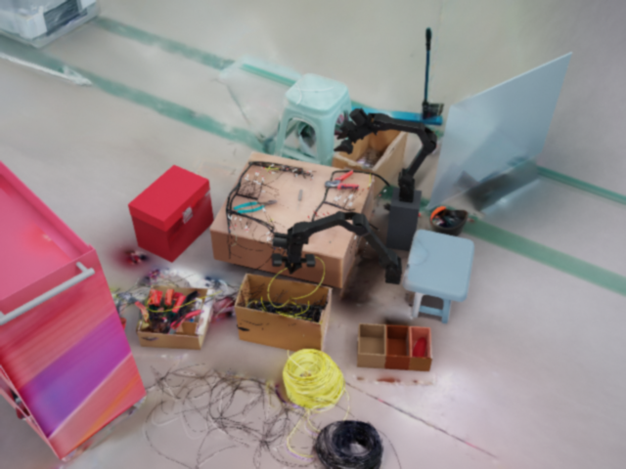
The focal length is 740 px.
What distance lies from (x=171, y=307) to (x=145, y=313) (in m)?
0.123

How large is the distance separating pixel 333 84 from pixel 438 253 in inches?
45.37

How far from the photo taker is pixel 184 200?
3599 millimetres

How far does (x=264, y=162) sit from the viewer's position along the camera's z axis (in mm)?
3767

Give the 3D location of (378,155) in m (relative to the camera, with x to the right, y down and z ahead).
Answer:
(0.378, -0.457, 4.291)

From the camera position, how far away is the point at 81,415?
2783mm

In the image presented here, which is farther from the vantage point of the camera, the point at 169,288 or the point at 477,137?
the point at 477,137

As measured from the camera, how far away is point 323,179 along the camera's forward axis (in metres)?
3.708

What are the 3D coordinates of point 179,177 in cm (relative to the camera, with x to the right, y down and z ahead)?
(-67.2, -28.8, 372.0)

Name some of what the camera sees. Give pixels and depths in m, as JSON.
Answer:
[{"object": "three-compartment open box", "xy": [389, 349], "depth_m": 3.328}, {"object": "black wire coil", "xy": [372, 439], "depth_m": 2.978}, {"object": "green plastic stool", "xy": [310, 105], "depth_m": 3.885}, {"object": "light blue stool", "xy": [449, 262], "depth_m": 3.436}]

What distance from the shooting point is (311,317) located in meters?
3.233

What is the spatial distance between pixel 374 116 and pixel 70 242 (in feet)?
4.874

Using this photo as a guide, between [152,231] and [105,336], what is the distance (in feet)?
3.391

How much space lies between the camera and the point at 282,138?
407.3 centimetres

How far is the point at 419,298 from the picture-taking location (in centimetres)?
338.0

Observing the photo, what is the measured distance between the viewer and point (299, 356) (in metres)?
3.230

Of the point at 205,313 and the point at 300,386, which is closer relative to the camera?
the point at 300,386

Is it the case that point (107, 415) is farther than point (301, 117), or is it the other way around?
point (301, 117)
